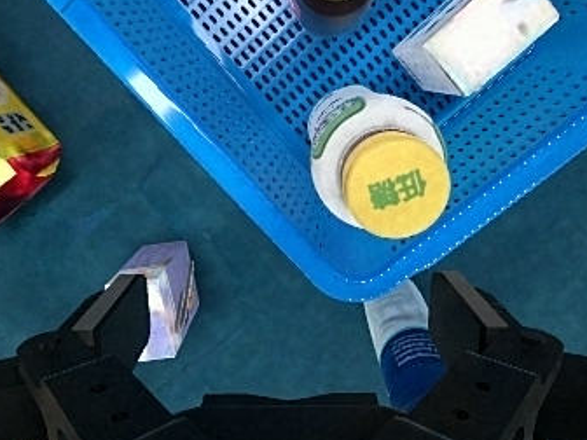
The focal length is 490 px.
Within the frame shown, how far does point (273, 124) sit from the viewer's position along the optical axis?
39.2 centimetres

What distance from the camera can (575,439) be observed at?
0.099 m

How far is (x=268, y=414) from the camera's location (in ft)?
0.266

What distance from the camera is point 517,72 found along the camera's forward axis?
37.3cm

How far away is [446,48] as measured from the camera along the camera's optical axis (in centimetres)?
27.4

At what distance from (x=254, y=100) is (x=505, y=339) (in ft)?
1.047

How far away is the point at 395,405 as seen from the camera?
29.6 centimetres

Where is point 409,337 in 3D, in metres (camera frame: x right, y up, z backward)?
(0.078, -0.078, -0.327)

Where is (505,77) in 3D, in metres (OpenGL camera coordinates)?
(0.164, 0.110, -0.377)

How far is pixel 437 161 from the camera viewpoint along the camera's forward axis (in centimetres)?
18.2

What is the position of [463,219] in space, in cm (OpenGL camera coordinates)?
(10.8, 0.1, -30.8)

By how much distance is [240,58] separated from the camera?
379mm

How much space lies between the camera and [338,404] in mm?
85
